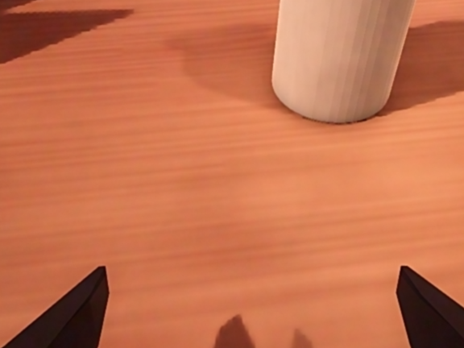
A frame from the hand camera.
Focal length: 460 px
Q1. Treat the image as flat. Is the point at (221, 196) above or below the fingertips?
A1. above

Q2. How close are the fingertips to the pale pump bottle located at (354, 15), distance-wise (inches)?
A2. 5.3 inches

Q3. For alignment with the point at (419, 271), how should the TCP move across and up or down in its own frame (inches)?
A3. 2.9 inches to the right, 1.5 inches down

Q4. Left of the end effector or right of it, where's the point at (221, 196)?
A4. left

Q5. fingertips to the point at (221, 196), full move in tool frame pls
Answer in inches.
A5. 0.5 inches to the left, 0.9 inches down, 3.5 inches forward

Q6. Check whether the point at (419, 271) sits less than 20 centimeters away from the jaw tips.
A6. yes

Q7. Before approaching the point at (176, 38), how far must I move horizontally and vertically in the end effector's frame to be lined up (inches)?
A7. 1.8 inches to the left, 1.1 inches up

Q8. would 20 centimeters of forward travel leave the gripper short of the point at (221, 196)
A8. no

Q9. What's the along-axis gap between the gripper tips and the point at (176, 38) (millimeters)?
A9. 215 millimeters

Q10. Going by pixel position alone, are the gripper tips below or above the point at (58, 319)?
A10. above

